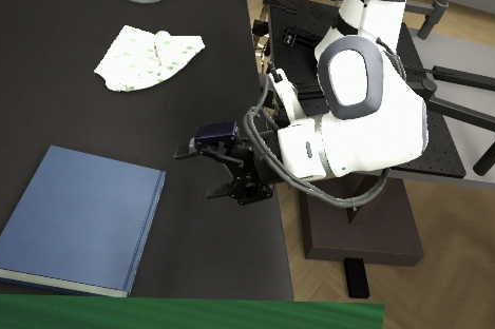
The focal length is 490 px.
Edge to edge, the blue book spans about 21 cm.
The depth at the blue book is 78 cm.
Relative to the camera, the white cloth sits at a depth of 112 cm.
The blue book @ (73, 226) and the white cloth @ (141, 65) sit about 45 cm from each other.
